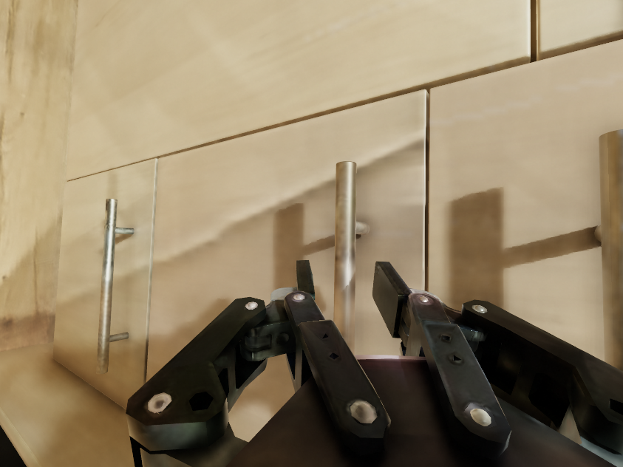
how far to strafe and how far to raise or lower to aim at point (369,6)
right: 2.7 centimetres / up: 15.7 centimetres
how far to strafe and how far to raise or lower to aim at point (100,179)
left: 30.3 centimetres / up: 0.7 centimetres
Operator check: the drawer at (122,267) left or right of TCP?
left
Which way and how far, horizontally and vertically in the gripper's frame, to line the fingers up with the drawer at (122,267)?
left: 24.0 centimetres / down: 9.3 centimetres
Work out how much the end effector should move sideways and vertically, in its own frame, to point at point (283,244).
left: 3.2 centimetres / down: 1.0 centimetres
